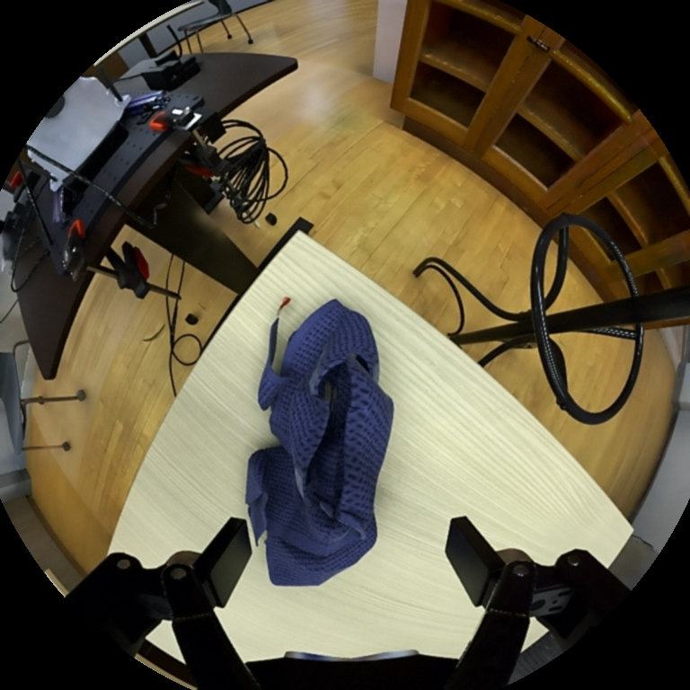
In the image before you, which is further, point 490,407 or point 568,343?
point 568,343

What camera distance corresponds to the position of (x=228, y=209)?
38.03 inches

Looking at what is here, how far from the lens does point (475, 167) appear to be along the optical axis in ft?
3.102

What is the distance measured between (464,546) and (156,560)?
1.332 feet

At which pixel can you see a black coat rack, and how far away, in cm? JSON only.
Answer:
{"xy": [516, 336], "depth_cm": 49.1}

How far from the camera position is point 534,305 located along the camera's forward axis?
0.252m

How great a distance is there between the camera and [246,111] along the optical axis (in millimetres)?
1014

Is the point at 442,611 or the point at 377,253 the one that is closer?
the point at 442,611

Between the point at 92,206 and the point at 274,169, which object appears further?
the point at 274,169

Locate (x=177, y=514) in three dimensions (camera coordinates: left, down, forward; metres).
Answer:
(0.194, 0.196, 0.212)

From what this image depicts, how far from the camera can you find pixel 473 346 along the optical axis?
3.047 feet

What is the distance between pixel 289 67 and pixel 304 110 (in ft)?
3.937

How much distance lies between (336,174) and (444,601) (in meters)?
1.344

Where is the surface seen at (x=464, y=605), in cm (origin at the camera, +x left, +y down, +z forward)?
(-16.7, 36.5, 20.5)

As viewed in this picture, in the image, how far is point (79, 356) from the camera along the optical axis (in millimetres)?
925

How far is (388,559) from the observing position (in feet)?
0.696

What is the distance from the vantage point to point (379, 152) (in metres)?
0.985

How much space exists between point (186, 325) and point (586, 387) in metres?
1.915
